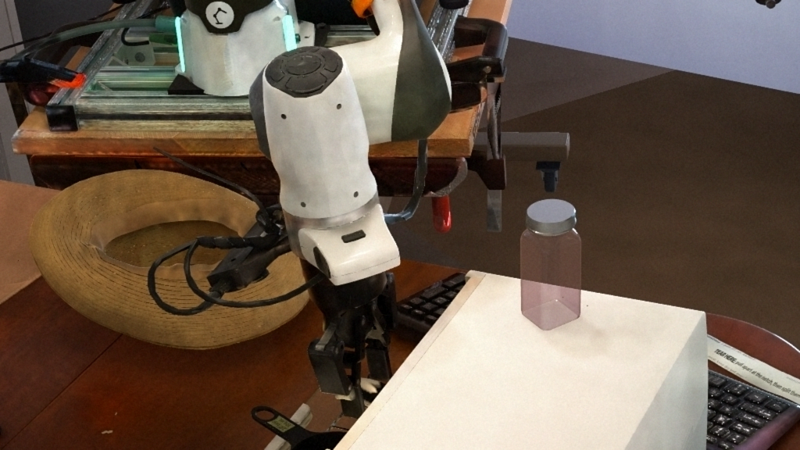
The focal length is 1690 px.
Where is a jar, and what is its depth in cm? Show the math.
Pixel: (544, 306)
Edge pixels: (520, 278), (581, 278)
Span in pixels = 581 - 520 = 61 px
Real span: about 5.4 cm
Distance = focal length * real span / span in pixels = 1690 * 5.4 / 61 = 149.6 cm
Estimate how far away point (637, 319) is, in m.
1.480
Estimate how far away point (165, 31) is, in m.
2.277
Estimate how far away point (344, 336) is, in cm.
155.3
